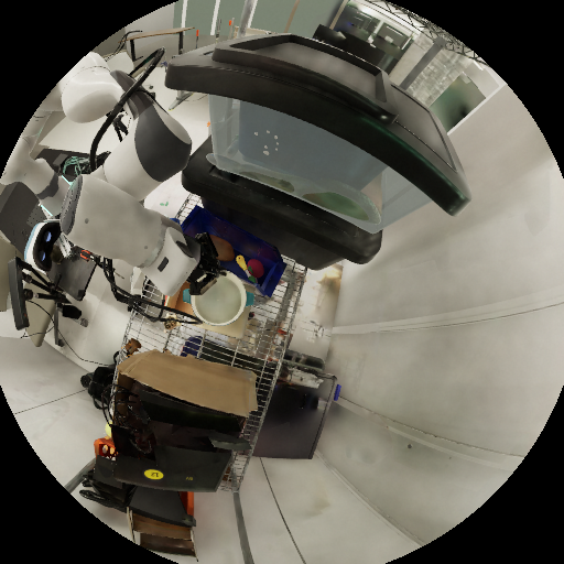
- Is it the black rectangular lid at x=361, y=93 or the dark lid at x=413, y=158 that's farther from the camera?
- The dark lid
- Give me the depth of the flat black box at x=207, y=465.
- Around 31.0cm
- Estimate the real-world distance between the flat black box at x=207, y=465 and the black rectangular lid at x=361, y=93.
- Around 70.4cm
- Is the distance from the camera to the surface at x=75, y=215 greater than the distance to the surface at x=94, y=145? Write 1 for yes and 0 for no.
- 0
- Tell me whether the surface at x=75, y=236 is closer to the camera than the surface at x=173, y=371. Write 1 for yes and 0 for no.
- 1
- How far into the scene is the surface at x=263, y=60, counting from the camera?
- Around 14.9cm
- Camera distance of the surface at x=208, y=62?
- Around 15.2cm
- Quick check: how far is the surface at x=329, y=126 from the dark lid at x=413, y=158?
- Around 11.3cm
